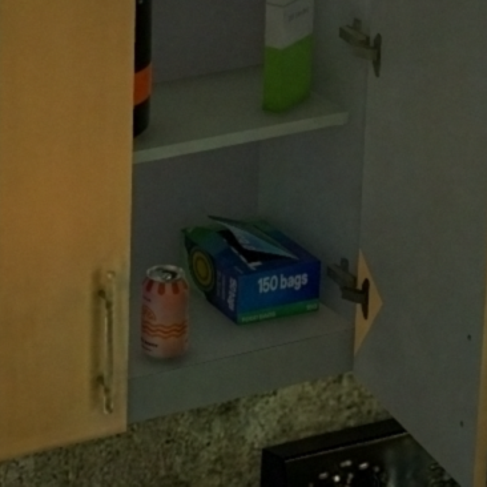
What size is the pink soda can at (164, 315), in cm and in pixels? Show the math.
Physical size ~ 13.1 cm
Opposite edges: (164, 265), (164, 358)
Apparent size = 358 - 265 = 93 px
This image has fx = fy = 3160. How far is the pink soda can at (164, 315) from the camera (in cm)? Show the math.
Depth = focal length * physical size / apparent size = 3160 * 13.1 / 93 = 445.1 cm
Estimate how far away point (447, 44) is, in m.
4.101
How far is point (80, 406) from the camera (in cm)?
429.4
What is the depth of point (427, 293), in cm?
425.0
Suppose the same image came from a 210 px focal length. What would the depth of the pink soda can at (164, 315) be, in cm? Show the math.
Depth = focal length * physical size / apparent size = 210 * 13.1 / 93 = 29.6 cm
